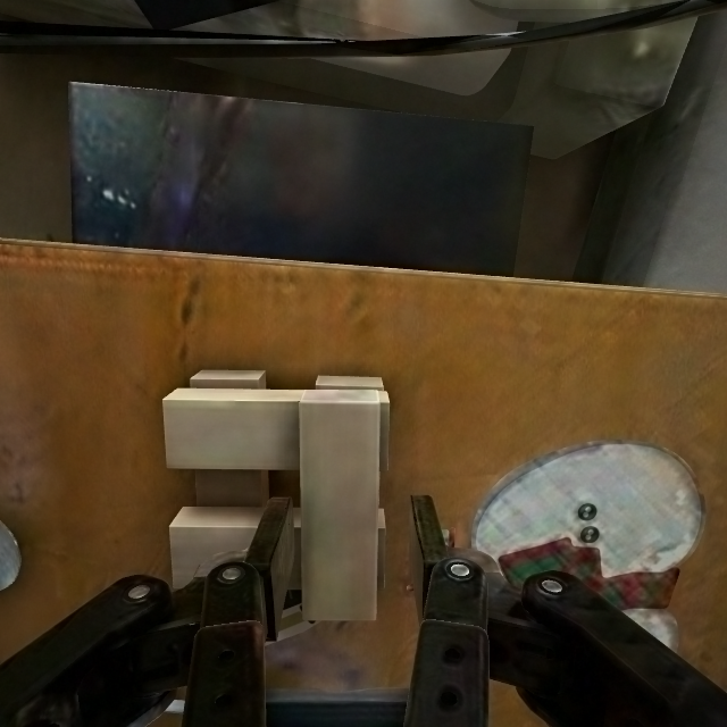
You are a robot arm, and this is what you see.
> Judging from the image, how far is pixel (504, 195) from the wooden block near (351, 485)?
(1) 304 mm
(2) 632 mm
(2) 632 mm
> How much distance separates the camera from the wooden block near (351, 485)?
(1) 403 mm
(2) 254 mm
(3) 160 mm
(3) 160 mm
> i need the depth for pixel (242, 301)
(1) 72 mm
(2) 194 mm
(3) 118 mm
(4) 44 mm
(2) 194 mm
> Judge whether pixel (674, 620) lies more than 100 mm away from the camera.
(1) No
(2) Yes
(2) Yes
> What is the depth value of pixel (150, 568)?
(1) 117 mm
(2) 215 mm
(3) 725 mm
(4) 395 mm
(2) 215 mm
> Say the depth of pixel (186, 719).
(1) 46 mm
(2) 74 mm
(2) 74 mm
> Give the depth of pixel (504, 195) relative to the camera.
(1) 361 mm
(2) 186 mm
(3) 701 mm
(3) 701 mm
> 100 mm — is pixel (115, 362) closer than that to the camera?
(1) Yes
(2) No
(2) No
